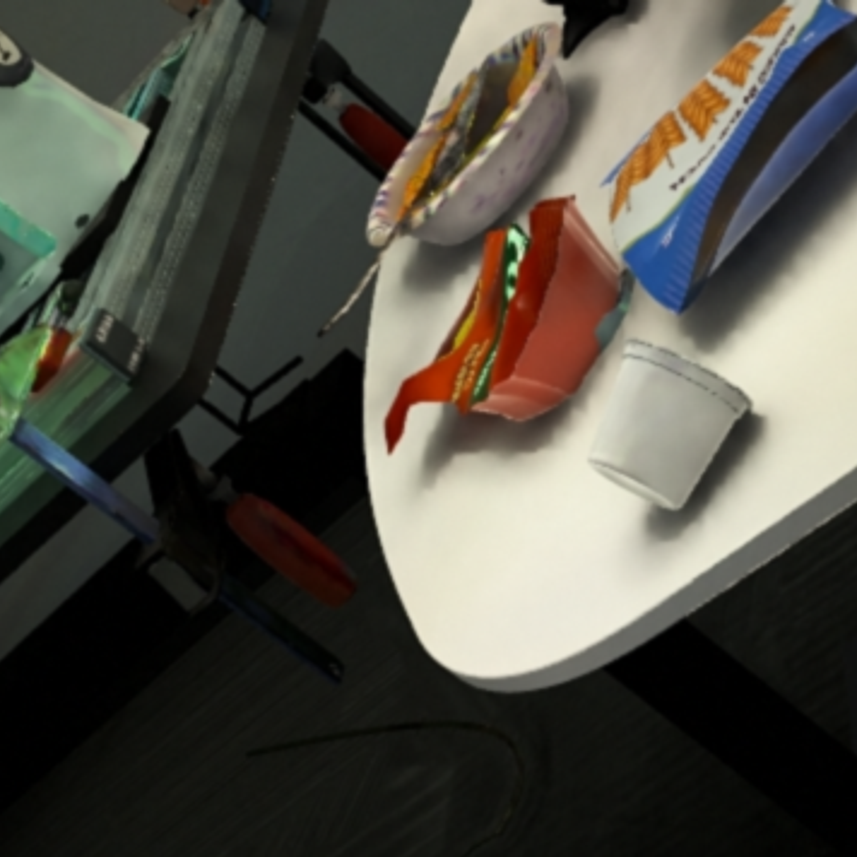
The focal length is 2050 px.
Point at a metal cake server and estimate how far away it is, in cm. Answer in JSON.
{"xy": [444, 172], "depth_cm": 110.0}
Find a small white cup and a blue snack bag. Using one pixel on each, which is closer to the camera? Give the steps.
Small white cup: at (660, 429), depth ≈ 69.8 cm
Blue snack bag: at (795, 75), depth ≈ 87.7 cm
Depths: 69.8 < 87.7
Closer: small white cup
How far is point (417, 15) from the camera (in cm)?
282.7
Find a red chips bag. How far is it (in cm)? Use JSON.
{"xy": [562, 297], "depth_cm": 84.9}
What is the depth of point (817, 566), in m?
2.09
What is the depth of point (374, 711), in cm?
275.6
